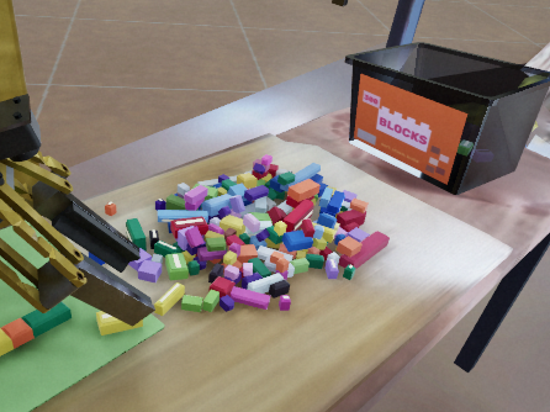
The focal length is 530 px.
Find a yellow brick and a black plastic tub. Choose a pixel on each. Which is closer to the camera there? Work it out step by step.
Yellow brick: pixel (169, 295), depth ≈ 43.1 cm
Black plastic tub: pixel (463, 125), depth ≈ 59.5 cm
Comparison: 43.1 < 59.5
Closer to the camera: yellow brick
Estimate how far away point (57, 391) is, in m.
0.36
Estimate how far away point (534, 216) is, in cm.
62.8
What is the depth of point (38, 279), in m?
0.31
